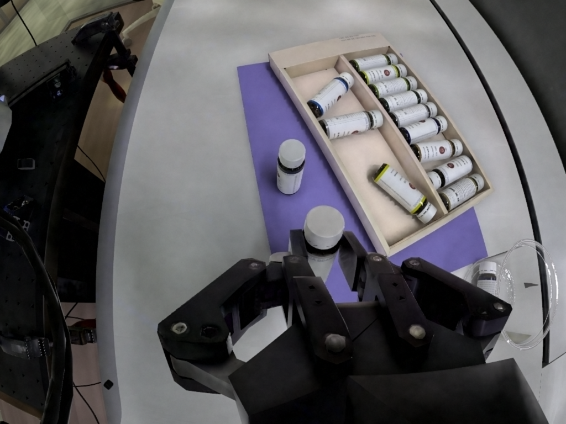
Query: please estimate depth for the point at (175, 92)
Reply in plain English.
Result: Roughly 33.3 cm.
Query: Which one is deeper in the image, the point at (97, 139) or the white bottle at (289, 180)? Reply in plain English.
Result: The point at (97, 139) sits farther back.
Query: How far is the point at (123, 393) from where the picture was taken? Reply in plain English.
Result: It's about 22.3 cm away.
Query: Which has the larger depth value, the point at (292, 120) or the point at (167, 322)? Reply in plain English.
Result: The point at (292, 120) is further.
Query: Now determine: the point at (213, 371) or the point at (17, 178), which is farther from the camera? Reply in plain English.
Result: The point at (17, 178), I'd say.
Query: Could you work out the distance between the point at (97, 139) and the white bottle at (289, 180)? Reply in plain English.
Result: Approximately 130.9 cm.
